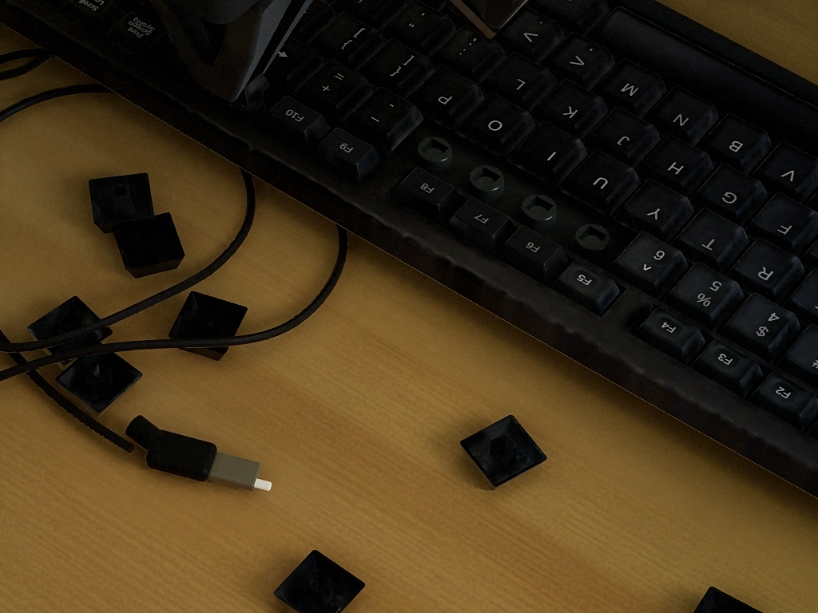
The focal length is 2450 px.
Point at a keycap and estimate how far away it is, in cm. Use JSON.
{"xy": [501, 452], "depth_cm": 68.1}
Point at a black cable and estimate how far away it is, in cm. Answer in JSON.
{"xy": [188, 284], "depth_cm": 71.8}
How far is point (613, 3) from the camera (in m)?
0.780
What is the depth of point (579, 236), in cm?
71.9
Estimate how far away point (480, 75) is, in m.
0.757
